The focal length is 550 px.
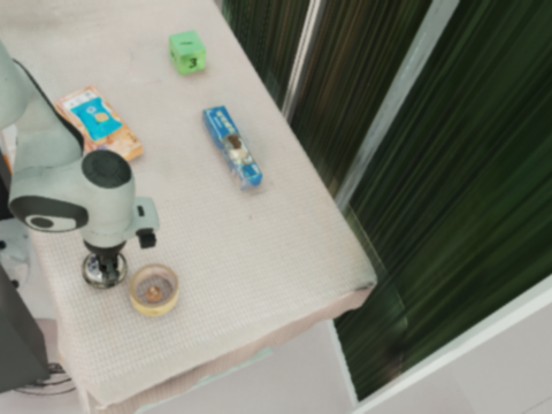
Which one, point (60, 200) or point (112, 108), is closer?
point (60, 200)

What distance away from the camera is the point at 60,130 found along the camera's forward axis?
86.3 centimetres

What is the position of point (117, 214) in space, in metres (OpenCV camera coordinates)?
(-0.246, 0.012, 0.863)

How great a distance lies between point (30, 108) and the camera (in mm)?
793

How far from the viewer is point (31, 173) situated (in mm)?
821

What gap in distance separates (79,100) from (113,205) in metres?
0.531

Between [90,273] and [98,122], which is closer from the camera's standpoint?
[90,273]

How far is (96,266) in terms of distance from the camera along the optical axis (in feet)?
3.503

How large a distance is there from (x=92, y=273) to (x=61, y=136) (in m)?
0.313

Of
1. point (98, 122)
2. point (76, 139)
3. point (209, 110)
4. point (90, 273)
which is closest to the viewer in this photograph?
point (76, 139)

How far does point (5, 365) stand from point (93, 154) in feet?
2.928

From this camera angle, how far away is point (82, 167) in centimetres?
80.7

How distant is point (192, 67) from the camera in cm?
139.8

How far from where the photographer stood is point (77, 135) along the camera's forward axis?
896 mm

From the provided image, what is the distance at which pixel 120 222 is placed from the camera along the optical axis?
898 millimetres

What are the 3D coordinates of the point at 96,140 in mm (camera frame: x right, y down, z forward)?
(-395, -144, 1221)

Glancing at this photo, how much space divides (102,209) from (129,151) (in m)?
0.409

